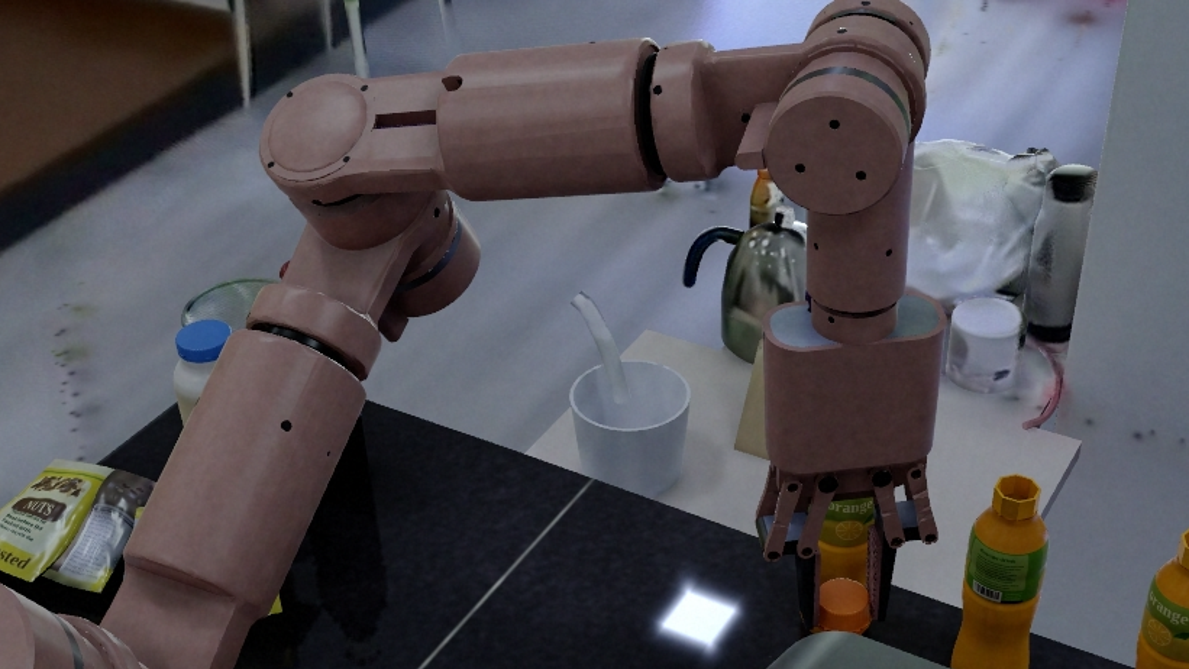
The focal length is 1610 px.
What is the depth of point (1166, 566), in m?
0.932
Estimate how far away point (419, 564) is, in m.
1.168
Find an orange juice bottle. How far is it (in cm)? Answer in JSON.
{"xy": [1186, 606], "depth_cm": 91.6}
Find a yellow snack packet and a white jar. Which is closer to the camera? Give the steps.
Yellow snack packet: pixel (31, 545), depth ~ 116.1 cm
White jar: pixel (986, 345), depth ~ 197.6 cm
Comparison: 116.1 < 197.6
Answer: yellow snack packet
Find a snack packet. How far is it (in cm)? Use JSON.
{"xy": [109, 524], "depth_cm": 116.5}
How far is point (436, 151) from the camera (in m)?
0.734
